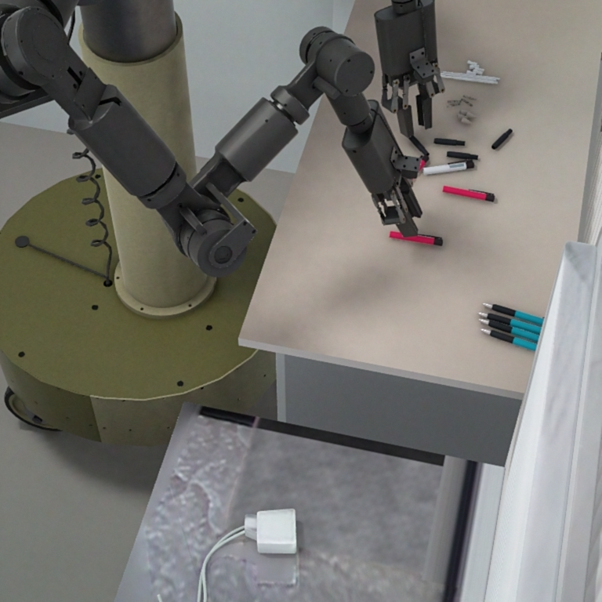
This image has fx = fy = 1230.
**Camera-to-pink writing instrument barrel at <429, 241> range? Measure in m.**
1.88

**Would you say the teal writing instrument at <519, 331> sits under 0.9 meters away from the camera? (yes/no)**
no

**Can you tell me whether the white box at <275, 537> or point <12, 12> is closer to the camera?**
point <12, 12>

**What depth would a depth sensor at the camera report for point <10, 410>? Measure in m.**
2.49

**I want to know how far the pink writing instrument barrel at <429, 241> is from the white box at <275, 537>. Measure in m.**
0.50

**From where this photo was taken, how far away is point <89, 348>? Measure in m.**
2.24

